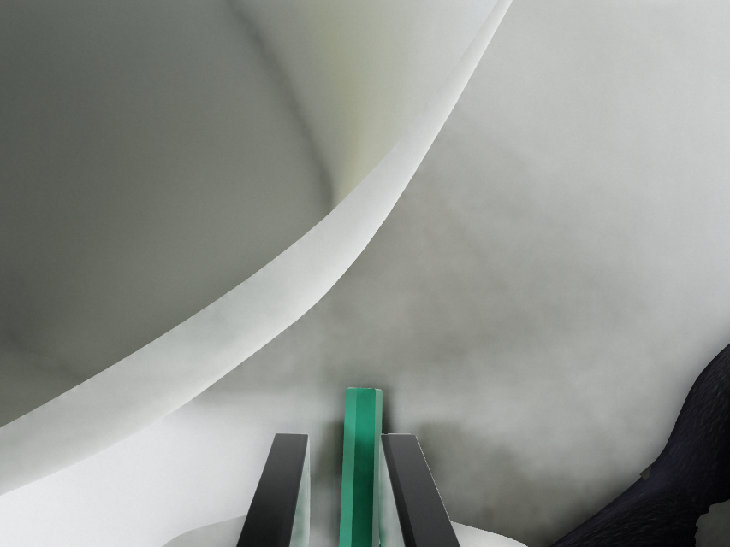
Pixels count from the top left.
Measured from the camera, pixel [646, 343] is 11.8 cm away.
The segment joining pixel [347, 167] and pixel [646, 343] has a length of 8.8 cm.
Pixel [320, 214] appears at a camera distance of 11.5 cm.
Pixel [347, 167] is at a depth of 10.4 cm.
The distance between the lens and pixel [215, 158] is 11.7 cm.
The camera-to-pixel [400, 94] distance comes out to 7.0 cm.
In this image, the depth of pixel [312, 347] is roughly 10.7 cm.
